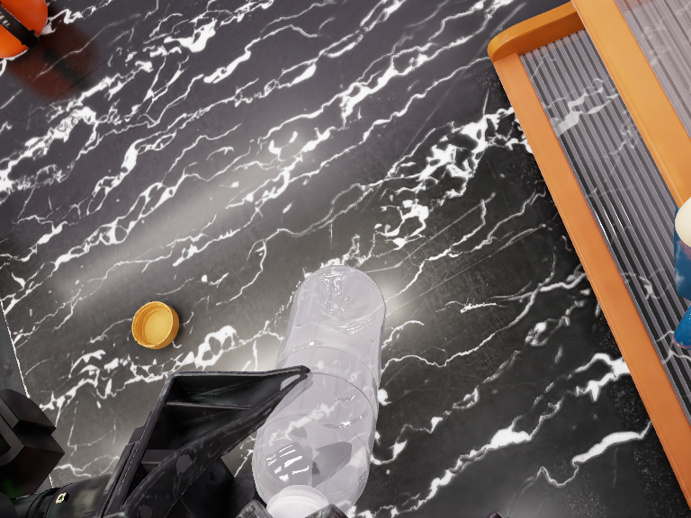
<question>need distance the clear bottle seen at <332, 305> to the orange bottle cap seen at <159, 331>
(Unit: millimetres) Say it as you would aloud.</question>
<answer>two hundred fifty millimetres</answer>
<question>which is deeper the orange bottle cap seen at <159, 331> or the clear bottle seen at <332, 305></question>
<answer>the orange bottle cap</answer>
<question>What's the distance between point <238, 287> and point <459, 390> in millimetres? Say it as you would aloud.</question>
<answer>two hundred eleven millimetres</answer>
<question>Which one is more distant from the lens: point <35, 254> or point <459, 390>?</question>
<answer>point <35, 254></answer>
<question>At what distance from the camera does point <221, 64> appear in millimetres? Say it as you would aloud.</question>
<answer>seven hundred fourteen millimetres</answer>
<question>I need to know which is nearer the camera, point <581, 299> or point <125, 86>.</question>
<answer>point <581, 299></answer>
